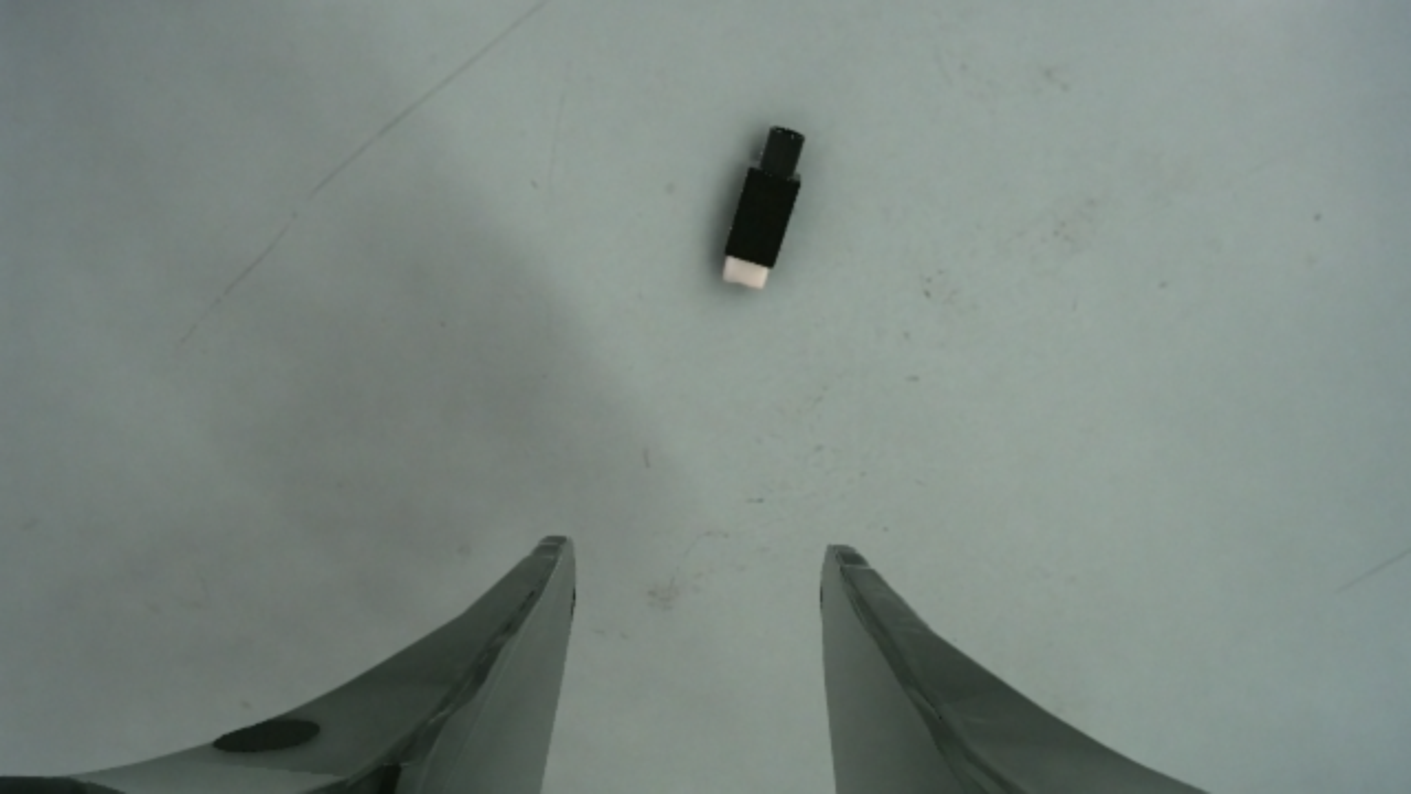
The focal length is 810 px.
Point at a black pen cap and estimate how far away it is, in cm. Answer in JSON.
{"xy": [774, 215], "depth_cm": 20.3}
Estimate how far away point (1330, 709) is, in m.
0.272
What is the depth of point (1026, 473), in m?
0.243
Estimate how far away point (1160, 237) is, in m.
0.208
